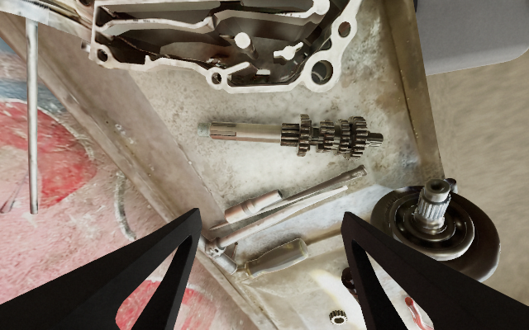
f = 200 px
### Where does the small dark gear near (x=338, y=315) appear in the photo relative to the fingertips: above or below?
Below

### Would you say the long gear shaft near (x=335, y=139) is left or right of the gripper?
Right

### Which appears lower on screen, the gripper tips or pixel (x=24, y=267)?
Pixel (x=24, y=267)

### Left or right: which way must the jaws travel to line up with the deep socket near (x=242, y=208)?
Left

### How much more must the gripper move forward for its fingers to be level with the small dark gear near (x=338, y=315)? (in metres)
0.124 m

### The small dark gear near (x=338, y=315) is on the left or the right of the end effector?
Right

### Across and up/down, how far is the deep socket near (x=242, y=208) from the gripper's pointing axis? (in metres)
Left 0.038 m and down 0.104 m

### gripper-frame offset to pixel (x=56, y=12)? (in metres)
Left 0.169 m, up 0.112 m and forward 0.102 m

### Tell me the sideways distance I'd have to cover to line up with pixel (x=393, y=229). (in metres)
Right 0.141 m

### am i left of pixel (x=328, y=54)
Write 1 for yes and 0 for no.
1

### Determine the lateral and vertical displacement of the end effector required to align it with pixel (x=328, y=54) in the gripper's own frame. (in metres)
Right 0.034 m and up 0.083 m

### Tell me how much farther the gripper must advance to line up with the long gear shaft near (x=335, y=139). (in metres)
0.119 m

